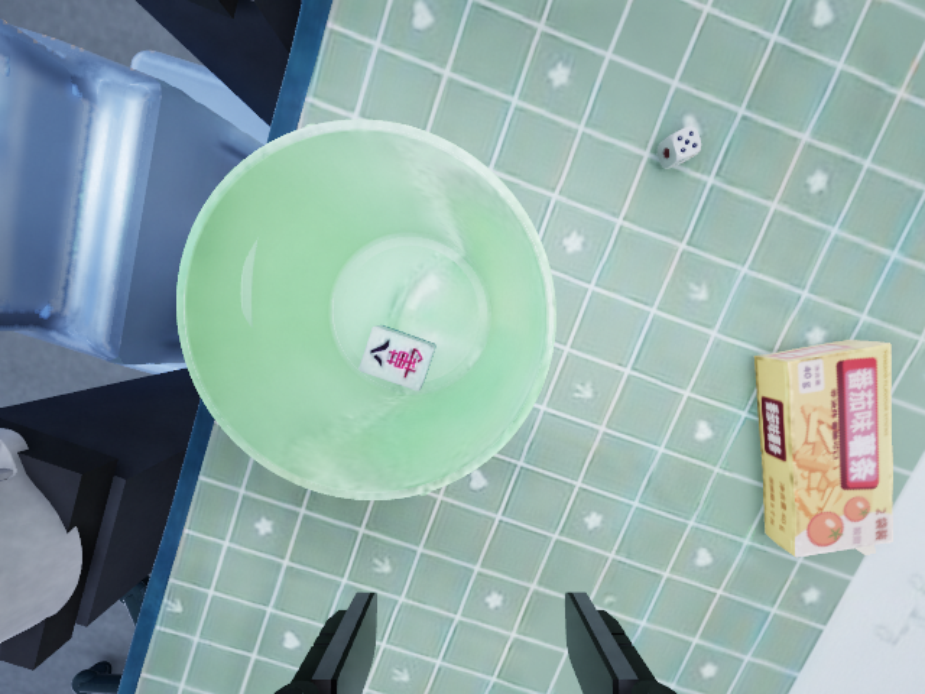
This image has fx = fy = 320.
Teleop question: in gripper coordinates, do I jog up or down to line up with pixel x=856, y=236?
up

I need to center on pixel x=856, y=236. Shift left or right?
right

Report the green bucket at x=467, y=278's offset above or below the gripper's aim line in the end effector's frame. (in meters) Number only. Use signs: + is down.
-0.160

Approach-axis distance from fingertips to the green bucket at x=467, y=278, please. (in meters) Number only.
0.099

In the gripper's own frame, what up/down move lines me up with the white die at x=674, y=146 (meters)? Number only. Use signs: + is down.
-0.236

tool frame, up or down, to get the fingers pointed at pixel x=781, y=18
up

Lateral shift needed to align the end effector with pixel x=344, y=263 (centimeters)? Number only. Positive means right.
-8.7

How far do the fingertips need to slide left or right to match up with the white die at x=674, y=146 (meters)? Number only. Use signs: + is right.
0.133

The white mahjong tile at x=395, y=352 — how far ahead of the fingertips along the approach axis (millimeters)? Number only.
88

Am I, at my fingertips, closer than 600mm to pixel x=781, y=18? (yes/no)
Yes.

